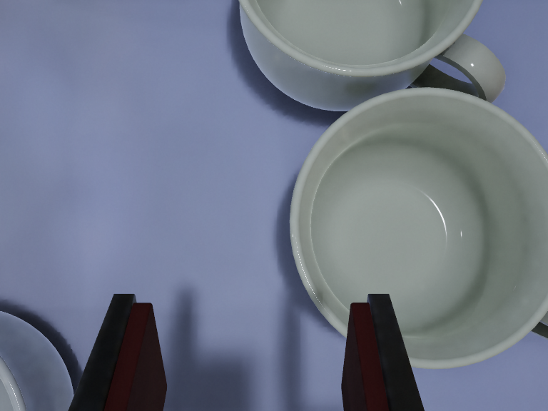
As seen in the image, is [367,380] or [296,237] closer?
[367,380]

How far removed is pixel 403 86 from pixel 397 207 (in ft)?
0.162

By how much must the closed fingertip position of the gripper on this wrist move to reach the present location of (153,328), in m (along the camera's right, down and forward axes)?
(-0.016, -0.004, -0.006)

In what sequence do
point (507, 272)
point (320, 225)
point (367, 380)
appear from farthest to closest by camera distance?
point (320, 225), point (507, 272), point (367, 380)

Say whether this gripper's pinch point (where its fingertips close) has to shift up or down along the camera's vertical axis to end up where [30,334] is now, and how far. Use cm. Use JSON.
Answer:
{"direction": "down", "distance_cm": 2.0}

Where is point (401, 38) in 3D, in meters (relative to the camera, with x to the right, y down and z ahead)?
(0.053, -0.070, 0.238)

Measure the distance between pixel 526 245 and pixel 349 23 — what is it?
0.117m

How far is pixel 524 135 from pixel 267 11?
11.8 centimetres

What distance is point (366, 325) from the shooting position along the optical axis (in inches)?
3.53

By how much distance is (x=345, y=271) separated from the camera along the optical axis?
22.7 centimetres

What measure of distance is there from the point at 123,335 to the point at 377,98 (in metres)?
0.114

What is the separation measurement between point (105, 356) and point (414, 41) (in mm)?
192

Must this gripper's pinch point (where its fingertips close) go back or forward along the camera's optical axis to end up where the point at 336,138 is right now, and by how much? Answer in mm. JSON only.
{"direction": "forward", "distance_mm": 73}

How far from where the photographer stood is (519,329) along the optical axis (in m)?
0.165

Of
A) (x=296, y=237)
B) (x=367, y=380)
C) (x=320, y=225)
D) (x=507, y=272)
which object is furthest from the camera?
(x=320, y=225)

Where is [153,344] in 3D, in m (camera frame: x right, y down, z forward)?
(-0.020, 0.023, 0.095)

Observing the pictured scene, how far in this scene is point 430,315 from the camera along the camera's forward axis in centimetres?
21.7

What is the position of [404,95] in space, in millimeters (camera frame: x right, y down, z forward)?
(40, -34, 174)

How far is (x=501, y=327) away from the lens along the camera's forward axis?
0.556 ft

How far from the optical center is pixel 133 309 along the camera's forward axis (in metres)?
0.092

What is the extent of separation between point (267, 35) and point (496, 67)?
0.074 meters

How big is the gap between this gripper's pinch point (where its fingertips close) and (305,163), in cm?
8.0

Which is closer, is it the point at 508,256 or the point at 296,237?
the point at 296,237

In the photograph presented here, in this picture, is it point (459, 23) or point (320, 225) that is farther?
point (320, 225)

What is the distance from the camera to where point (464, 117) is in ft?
0.587

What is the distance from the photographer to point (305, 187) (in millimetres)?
170

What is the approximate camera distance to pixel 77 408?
0.252 ft
